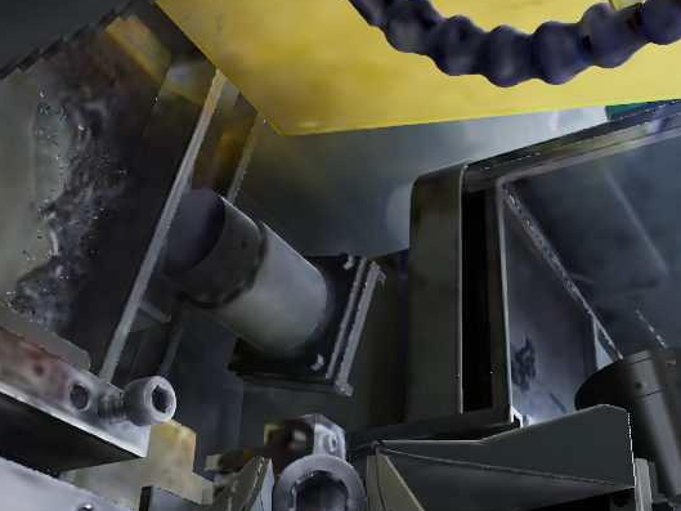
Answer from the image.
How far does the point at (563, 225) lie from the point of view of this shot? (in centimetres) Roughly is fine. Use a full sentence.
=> The distance between the camera and the point at (563, 225) comes out to 196 cm.
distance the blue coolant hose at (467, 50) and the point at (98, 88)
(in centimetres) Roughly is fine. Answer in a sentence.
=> The distance of the blue coolant hose at (467, 50) from the point at (98, 88) is about 61 cm.
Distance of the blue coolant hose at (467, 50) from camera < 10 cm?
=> no
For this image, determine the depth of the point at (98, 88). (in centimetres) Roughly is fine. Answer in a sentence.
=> From the lens, the point at (98, 88) is about 80 cm away.
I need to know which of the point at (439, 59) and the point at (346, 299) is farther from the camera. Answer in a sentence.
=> Of the pair the point at (439, 59) and the point at (346, 299), the one farther out is the point at (346, 299).
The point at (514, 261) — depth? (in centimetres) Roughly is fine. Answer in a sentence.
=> The point at (514, 261) has a depth from the camera of 181 cm.
